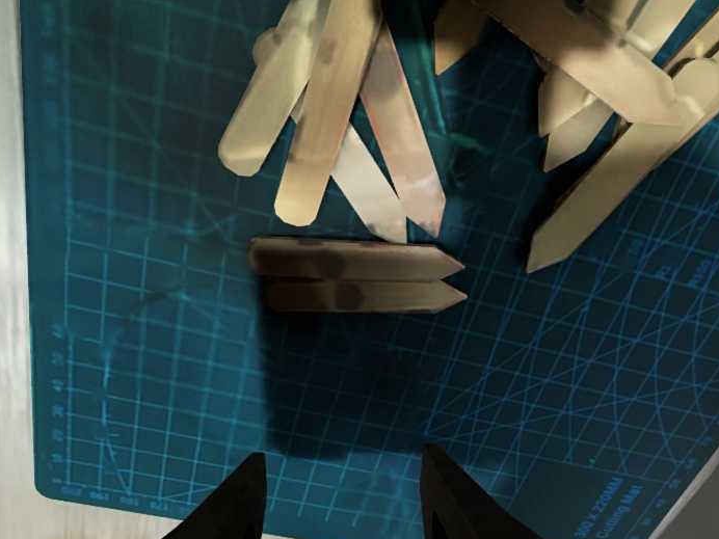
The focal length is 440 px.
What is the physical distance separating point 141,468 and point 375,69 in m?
0.147

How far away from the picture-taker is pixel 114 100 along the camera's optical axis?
0.107 m

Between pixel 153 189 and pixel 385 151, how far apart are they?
61mm

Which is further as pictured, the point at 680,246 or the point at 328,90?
the point at 680,246

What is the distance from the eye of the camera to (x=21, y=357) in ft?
0.447

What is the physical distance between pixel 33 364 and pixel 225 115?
0.321 ft

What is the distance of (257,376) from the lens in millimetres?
136

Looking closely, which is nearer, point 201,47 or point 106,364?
point 201,47

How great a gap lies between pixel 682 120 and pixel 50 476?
21.6cm

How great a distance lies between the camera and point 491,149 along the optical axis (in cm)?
11.1

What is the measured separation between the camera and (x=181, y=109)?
10.7 cm

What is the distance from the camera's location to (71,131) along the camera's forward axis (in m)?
0.109

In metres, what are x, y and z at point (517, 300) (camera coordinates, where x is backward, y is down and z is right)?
(-0.127, 0.009, 0.046)

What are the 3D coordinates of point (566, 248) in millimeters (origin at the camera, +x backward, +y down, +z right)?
(-116, -5, 55)

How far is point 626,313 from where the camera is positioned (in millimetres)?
129

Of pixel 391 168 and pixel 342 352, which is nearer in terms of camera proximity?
pixel 391 168

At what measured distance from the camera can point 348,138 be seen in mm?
108
